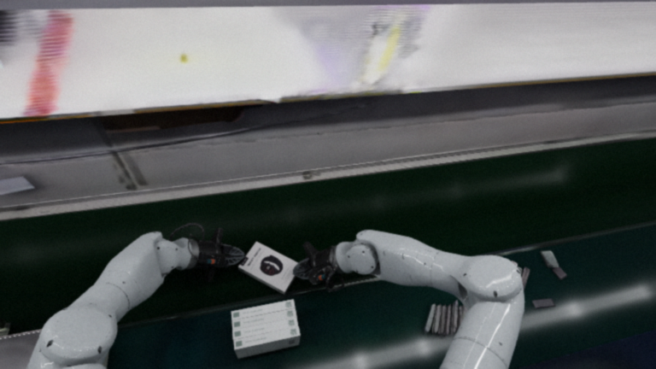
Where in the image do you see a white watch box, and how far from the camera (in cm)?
(279,272), 107.0 cm

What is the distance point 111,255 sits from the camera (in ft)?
3.510

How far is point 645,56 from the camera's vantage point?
117.9 centimetres

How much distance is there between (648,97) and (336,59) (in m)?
1.411

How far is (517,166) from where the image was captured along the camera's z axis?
1482mm

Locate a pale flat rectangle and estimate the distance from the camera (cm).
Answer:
(11, 185), 100.5 cm

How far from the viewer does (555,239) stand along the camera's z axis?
1277mm

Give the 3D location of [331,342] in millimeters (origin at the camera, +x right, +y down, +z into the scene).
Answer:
(11, 438, 984)

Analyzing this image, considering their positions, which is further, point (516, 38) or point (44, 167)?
point (516, 38)

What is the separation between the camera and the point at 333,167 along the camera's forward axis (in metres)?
1.333

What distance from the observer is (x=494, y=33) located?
116.5 centimetres

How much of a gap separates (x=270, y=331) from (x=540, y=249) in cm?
96.1

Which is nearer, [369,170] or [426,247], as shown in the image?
[426,247]

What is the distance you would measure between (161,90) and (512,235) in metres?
1.201

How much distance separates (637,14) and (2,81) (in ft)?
6.756

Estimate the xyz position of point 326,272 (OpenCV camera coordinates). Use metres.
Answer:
(-0.003, 0.221, 0.888)

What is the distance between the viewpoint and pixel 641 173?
5.031 feet

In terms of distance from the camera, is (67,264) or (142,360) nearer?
(142,360)

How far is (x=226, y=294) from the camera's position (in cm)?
103.7
